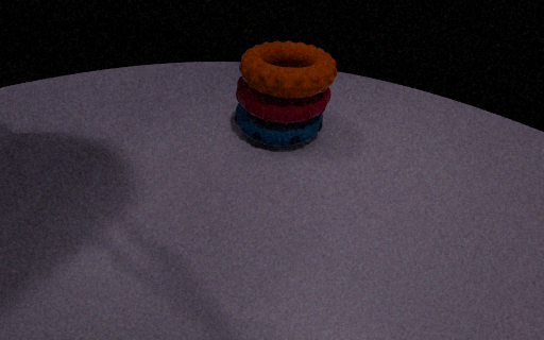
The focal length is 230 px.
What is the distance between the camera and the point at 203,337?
0.116m

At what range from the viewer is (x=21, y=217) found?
16.0 centimetres

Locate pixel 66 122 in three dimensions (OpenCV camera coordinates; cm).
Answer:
(-21.9, -5.0, 24.1)

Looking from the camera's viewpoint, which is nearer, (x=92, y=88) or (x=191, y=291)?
(x=191, y=291)

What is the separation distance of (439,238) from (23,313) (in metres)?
0.257

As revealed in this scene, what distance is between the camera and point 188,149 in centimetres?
22.0

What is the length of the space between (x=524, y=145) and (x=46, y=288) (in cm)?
43.6

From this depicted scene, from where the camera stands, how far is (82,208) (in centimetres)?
16.7

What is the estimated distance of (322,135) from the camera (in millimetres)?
246

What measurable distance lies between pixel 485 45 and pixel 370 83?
2.701ft

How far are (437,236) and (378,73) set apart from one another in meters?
1.219

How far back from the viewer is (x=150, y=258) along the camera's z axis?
14.3 cm

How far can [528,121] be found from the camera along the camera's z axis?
1071mm

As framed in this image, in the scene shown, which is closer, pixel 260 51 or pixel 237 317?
pixel 237 317

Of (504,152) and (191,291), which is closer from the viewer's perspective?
(191,291)

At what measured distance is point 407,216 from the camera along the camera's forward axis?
6.92 inches

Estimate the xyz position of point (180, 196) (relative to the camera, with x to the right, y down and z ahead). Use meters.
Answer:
(-0.073, 0.021, 0.179)
